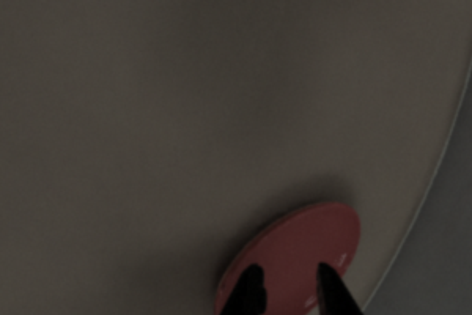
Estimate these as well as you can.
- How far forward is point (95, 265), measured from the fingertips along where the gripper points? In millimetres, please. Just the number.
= 28
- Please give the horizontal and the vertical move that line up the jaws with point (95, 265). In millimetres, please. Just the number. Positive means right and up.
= -123, -35
